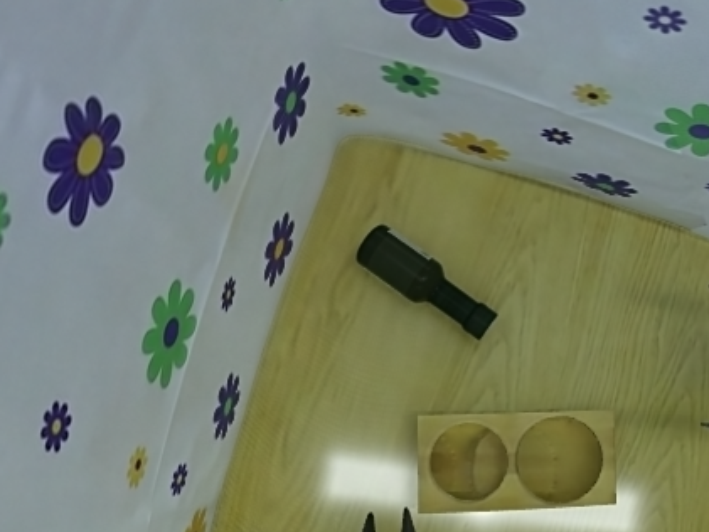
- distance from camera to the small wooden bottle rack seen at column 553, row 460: 55.1 cm
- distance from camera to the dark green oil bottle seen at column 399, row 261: 58.4 cm
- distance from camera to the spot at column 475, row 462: 56.0 cm
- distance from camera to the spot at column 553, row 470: 54.9 cm
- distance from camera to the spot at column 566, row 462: 54.9 cm
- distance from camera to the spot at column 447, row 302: 57.8 cm
